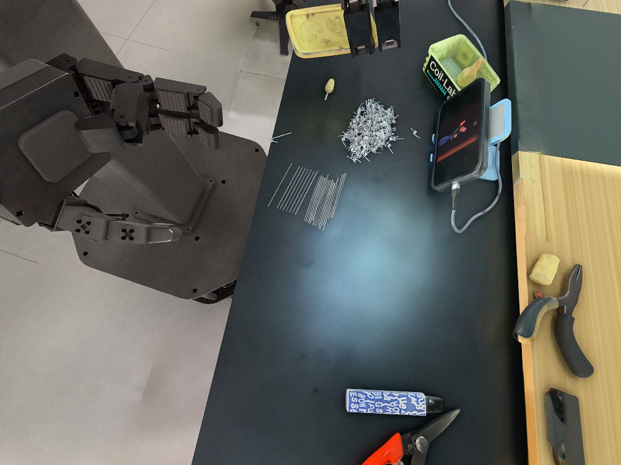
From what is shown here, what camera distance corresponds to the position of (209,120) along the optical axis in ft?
1.020

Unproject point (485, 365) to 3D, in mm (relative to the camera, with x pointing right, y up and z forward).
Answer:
(209, -160, 352)

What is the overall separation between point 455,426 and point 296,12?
54.5 cm

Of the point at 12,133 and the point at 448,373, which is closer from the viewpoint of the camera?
the point at 12,133

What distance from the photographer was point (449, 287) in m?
0.379

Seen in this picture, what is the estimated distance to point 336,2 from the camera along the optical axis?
0.532 m

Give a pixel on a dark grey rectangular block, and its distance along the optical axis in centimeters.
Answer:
[565,454], 29.4 centimeters

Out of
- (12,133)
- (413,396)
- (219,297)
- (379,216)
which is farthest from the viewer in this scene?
(219,297)

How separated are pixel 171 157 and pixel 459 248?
0.609 m

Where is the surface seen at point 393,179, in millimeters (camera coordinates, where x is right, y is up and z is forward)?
(120, 78, 425)

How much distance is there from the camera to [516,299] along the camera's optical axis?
37.7 cm

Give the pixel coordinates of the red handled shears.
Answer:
(397, 448)

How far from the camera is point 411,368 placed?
34.9 centimetres

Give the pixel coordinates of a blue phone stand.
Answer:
[499,132]

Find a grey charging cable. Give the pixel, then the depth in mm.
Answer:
(496,163), 428 mm

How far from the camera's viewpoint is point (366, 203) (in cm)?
41.2

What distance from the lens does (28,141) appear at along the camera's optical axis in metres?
0.223

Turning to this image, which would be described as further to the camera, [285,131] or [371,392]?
[285,131]

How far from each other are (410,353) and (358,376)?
69 millimetres

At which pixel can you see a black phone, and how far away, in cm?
(471, 154), 36.2 cm

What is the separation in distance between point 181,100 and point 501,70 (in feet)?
1.677

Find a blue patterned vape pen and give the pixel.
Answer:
[353, 399]

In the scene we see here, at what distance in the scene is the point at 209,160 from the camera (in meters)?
0.899
